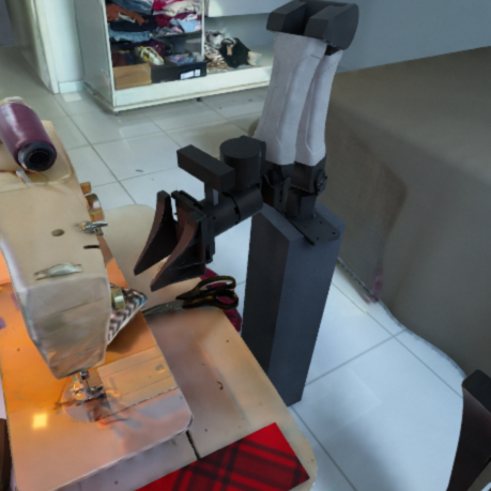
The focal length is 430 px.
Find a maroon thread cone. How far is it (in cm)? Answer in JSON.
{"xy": [9, 116], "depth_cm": 48.4}
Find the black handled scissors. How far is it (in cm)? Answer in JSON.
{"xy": [204, 298], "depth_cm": 67.2}
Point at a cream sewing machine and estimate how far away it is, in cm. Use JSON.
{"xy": [127, 385], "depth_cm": 49.1}
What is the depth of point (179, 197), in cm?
57.2
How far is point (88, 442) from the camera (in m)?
0.438
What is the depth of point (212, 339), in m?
0.624
